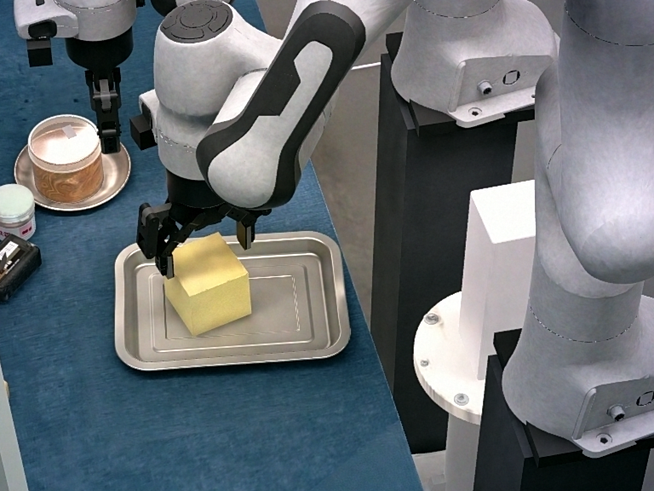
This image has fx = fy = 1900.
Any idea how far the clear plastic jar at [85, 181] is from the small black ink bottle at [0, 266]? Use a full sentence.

The real-world distance between the clear plastic jar at [85, 181] and the small black ink bottle at [0, 266] is approximately 0.5ft.

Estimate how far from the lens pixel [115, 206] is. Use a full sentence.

By my estimate, pixel [115, 206] is 7.2ft from the camera.

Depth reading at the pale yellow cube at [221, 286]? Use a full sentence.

Seen from the camera, the pale yellow cube at [221, 286] lies at a depth of 6.7ft.

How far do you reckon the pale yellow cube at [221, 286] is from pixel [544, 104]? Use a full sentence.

The vector from the pale yellow cube at [221, 286] to pixel [544, 104] has a length of 1.4ft.

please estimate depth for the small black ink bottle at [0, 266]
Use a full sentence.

The camera is separated from the small black ink bottle at [0, 266] by 6.9ft.

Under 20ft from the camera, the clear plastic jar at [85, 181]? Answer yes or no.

yes

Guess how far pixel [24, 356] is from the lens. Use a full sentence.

The estimated depth of pixel [24, 356] from the camera is 6.7ft.

